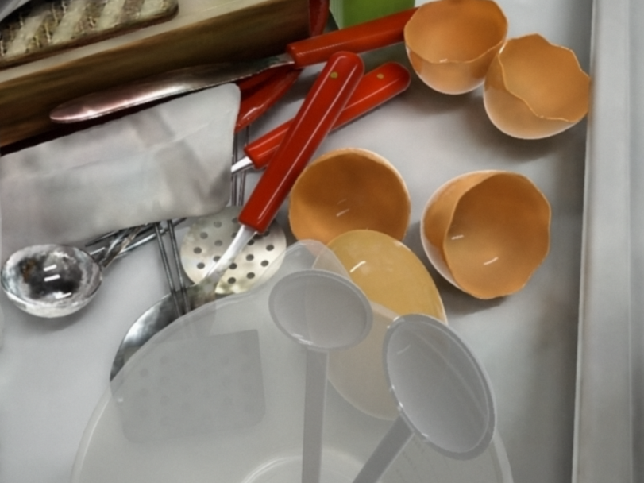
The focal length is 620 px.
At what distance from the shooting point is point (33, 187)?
0.768ft

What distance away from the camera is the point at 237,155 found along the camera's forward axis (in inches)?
10.82

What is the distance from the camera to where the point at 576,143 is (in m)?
0.277

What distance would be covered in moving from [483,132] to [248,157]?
10.7 centimetres

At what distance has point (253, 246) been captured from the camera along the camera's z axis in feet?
0.806

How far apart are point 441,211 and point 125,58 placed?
0.471ft

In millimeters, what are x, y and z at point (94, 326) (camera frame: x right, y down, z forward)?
(-86, 32, 231)

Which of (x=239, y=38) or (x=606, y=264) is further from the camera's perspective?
(x=239, y=38)

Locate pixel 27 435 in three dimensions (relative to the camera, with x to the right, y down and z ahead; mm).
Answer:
(-100, 66, 208)

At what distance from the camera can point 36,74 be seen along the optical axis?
23.7 cm

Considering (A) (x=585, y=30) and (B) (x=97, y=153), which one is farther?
(A) (x=585, y=30)

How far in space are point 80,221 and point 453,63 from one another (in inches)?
6.51

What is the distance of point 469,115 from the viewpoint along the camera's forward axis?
11.35 inches

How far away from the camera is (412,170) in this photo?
10.64 inches

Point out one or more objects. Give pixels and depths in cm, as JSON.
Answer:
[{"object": "orange egg shell halves", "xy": [539, 75], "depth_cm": 27.9}, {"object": "large measuring spoon", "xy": [454, 392], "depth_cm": 12.6}, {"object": "eggshell", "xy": [460, 25], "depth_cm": 29.3}, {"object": "skimmer", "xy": [187, 249], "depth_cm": 24.4}]

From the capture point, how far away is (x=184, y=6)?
0.850 feet

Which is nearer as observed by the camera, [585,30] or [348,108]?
[348,108]

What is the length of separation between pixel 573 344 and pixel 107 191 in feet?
0.594
